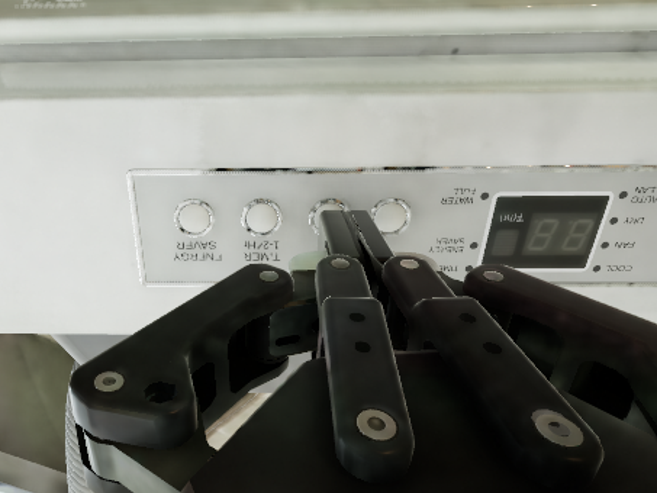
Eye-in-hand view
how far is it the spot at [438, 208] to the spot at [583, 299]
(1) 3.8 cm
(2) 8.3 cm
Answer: (2)
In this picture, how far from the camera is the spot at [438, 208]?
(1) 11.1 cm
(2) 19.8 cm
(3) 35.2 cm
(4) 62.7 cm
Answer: (2)
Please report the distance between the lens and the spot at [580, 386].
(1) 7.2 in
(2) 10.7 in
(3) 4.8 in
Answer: (3)
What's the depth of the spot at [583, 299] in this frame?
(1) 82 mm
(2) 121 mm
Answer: (2)
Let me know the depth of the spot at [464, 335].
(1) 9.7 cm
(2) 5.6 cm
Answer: (1)
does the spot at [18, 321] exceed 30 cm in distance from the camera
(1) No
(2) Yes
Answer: (1)
